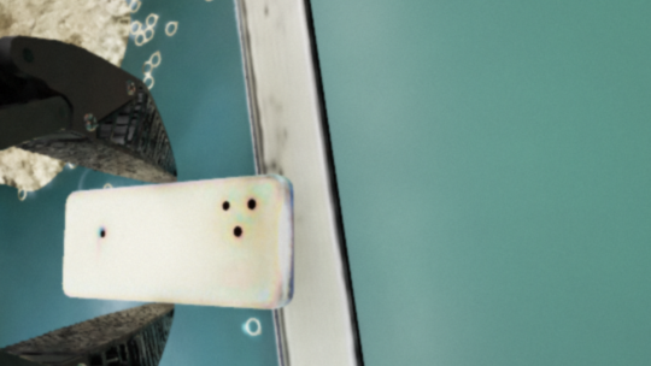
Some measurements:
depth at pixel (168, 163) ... 17.9 cm
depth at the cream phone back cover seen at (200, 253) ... 17.9 cm
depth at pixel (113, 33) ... 28.8 cm
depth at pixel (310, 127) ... 22.5 cm
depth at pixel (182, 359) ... 24.2 cm
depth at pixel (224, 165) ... 24.5 cm
